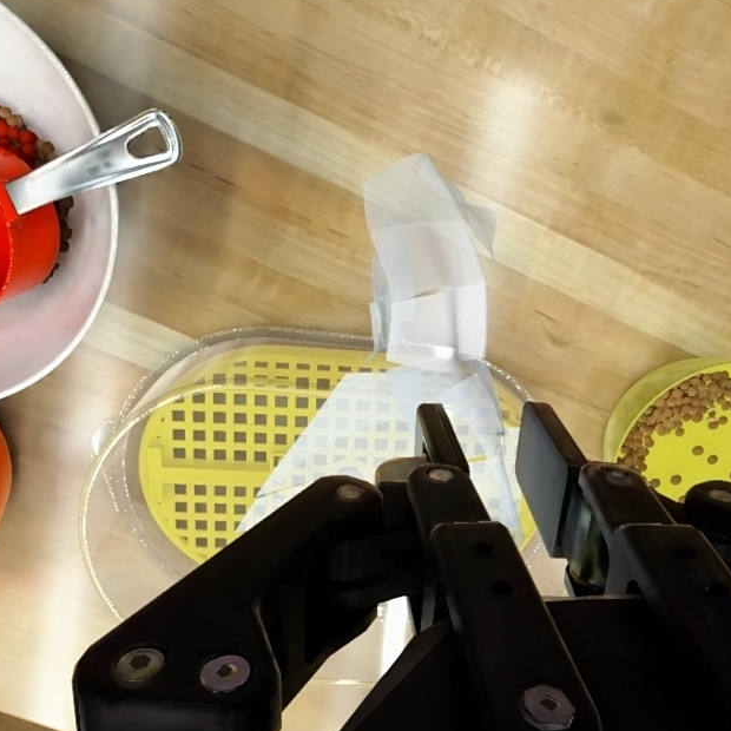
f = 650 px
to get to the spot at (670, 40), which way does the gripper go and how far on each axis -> right by 11.9cm / up by 12.1cm / forward by 18.4cm
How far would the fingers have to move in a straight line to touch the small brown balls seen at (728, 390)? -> approx. 24.7cm
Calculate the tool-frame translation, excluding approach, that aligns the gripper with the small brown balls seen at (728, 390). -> right by 16.9cm / down by 5.4cm
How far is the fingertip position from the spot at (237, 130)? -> approx. 22.2cm
